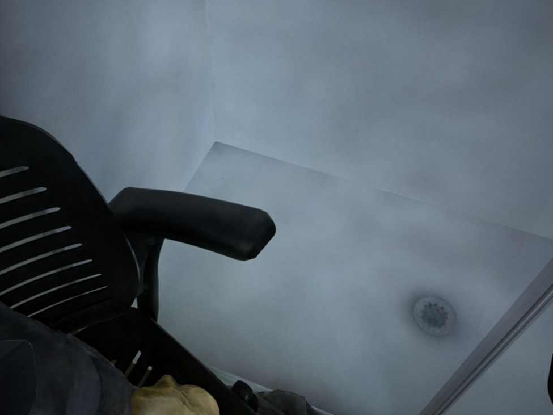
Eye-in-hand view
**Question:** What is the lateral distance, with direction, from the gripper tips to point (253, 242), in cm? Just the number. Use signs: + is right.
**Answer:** -1.3

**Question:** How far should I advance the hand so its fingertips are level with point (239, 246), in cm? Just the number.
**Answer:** 33.7

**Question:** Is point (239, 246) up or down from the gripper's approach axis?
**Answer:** down

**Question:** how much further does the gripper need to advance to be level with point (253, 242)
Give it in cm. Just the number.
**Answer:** 34.1

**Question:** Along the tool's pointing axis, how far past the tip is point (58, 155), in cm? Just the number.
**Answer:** 38.2

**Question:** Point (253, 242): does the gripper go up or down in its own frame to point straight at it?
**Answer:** down

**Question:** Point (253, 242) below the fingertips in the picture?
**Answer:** no

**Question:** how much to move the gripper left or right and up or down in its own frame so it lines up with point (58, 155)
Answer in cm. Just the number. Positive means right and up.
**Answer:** [-19.2, -4.3]

